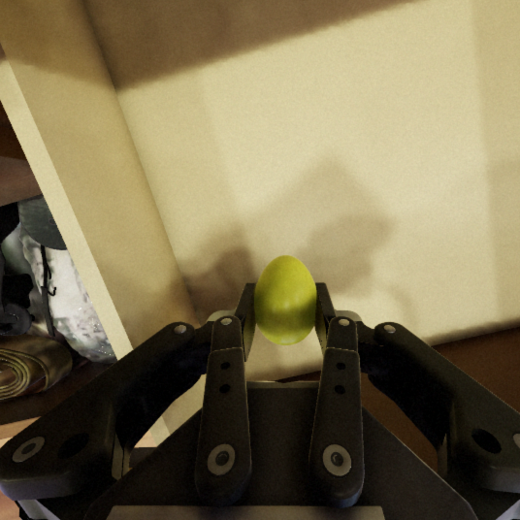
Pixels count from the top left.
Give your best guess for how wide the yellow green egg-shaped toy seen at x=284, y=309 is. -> 3.4 cm
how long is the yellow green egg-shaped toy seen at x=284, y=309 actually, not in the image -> 5.0 cm
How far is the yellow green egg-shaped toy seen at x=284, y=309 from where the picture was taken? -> 12.6 cm
